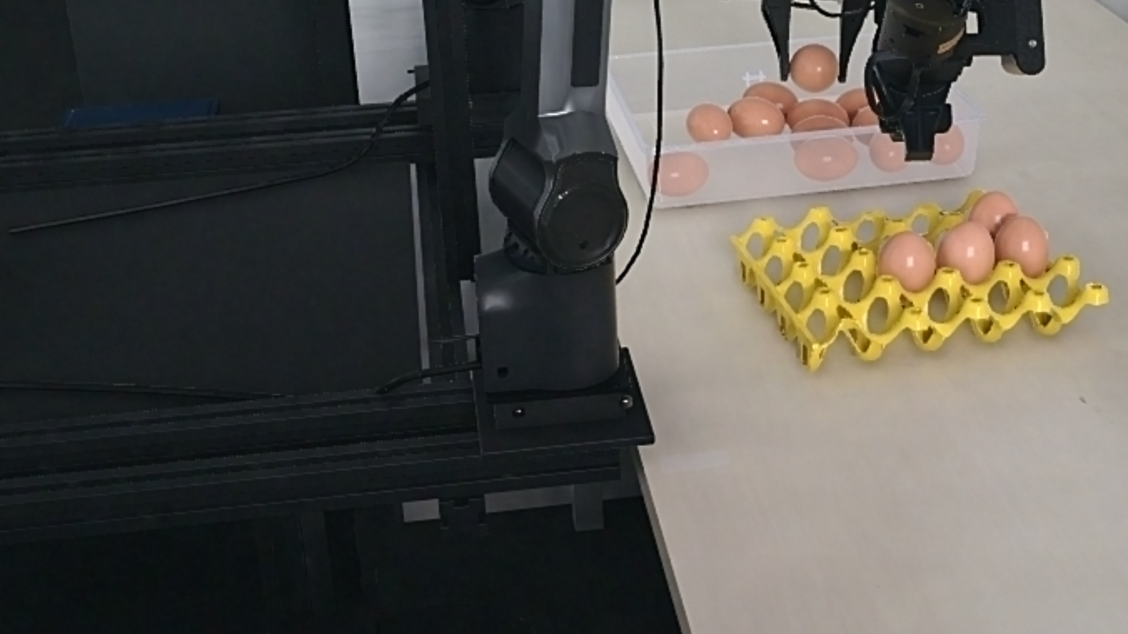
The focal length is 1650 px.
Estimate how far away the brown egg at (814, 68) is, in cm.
138.6
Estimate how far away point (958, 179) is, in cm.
149.5
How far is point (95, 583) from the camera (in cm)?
134.3
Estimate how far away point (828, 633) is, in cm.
90.9
